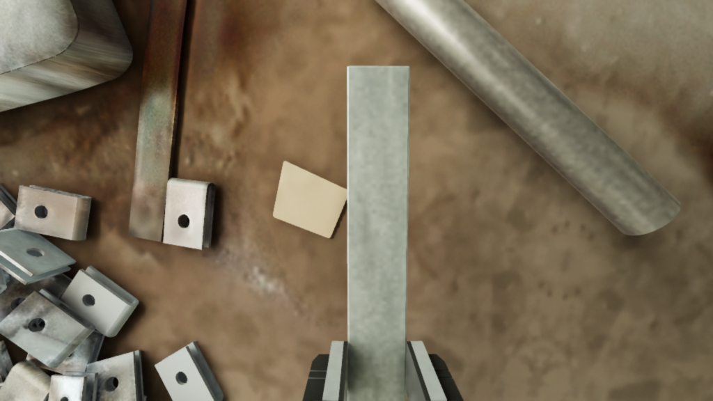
Input: The flat steel strip near x=154, y=190 — depth (centimeters)? Return JSON.
Output: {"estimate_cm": 20.3}
Input: Depth order question: does the grey flat steel bar near x=384, y=295 come after the beige cardboard scrap near x=295, y=193 going away from the camera? Return JSON.
Output: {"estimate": false}
Input: Could you figure out which of the point at x=374, y=137 and the hammer near x=633, y=211 is farther away? Return JSON.
Output: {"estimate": "hammer near x=633, y=211"}
